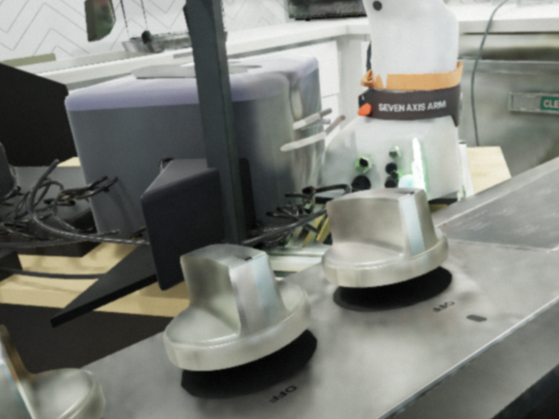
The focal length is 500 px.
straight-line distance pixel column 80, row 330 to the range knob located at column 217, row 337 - 677 mm
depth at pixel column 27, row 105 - 1134 mm
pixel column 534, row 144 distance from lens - 1323 mm
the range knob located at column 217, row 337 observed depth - 157 mm
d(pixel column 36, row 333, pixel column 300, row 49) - 1269 mm
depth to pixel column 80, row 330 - 757 mm
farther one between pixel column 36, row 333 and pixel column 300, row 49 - Pixel column 300, row 49
